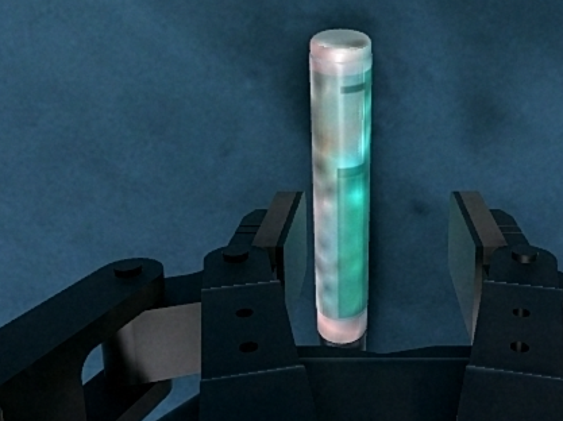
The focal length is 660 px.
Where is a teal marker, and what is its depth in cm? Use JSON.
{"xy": [350, 263], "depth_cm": 19.7}
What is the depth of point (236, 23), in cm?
18.2
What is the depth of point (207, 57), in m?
0.19
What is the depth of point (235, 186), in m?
0.20
